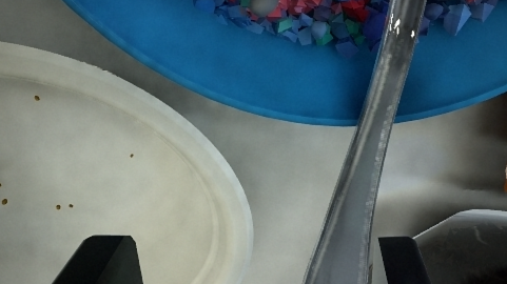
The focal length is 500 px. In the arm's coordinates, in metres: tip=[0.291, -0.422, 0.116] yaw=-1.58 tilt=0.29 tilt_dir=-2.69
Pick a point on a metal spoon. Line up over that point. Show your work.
Metal spoon: at (344, 265)
Going straight down, the gripper lands at: (243, 89)
Offset right in the image ≈ 0.028 m
Offset up in the image ≈ -0.060 m
Image right, in the arm's axes = (cos(yaw), sin(yaw)) = (cos(-1.58), sin(-1.58)) = (-0.009, -1.000)
Image up, in the arm's axes = (-sin(yaw), cos(yaw)) = (1.000, -0.009)
Move = offset right * image right + offset up * image up = 0.028 * (-0.009, -1.000) + (-0.060) * (1.000, -0.009) = (-0.060, -0.027) m
Goal = tip + move = (0.291, -0.422) + (-0.060, -0.027) = (0.231, -0.449) m
Distance to move = sqrt((-0.060)^2 + (-0.027)^2) = 0.066 m
Already lined up (within 0.02 m)? 0.066 >= 0.02, so no
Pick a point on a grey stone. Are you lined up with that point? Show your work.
Grey stone: at (265, 3)
Going straight down, the gripper lands at: (243, 89)
Offset right in the image ≈ 0.008 m
Offset up in the image ≈ 0.019 m
Image right, in the arm's axes = (cos(yaw), sin(yaw)) = (cos(-1.58), sin(-1.58)) = (-0.009, -1.000)
Image up, in the arm's axes = (-sin(yaw), cos(yaw)) = (1.000, -0.009)
Move = offset right * image right + offset up * image up = 0.008 * (-0.009, -1.000) + 0.019 * (1.000, -0.009) = (0.019, -0.008) m
Goal = tip + move = (0.291, -0.422) + (0.019, -0.008) = (0.310, -0.430) m
Distance to move = sqrt(0.019^2 + (-0.008)^2) = 0.021 m
Lined up (within 0.02 m)? 0.021 >= 0.02, so no
